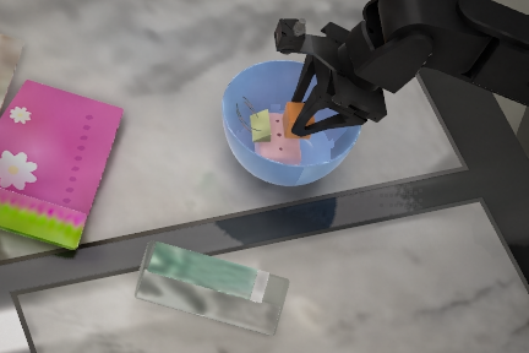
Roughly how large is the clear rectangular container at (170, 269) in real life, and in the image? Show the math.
Real size ≈ 14.7 cm
Opposite edges: (139, 268), (282, 307)
Size in pixels = √((282 − 139)² + (307 − 268)²) = 148 px
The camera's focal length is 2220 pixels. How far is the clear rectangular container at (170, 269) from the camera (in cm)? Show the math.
Depth = focal length × real size / size in pixels = 2220 × 14.7 / 148 = 220.5 cm
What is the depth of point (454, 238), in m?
2.345
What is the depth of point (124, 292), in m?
2.237
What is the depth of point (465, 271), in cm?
231.9
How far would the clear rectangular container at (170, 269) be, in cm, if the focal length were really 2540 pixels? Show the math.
Depth = focal length × real size / size in pixels = 2540 × 14.7 / 148 = 252.3 cm
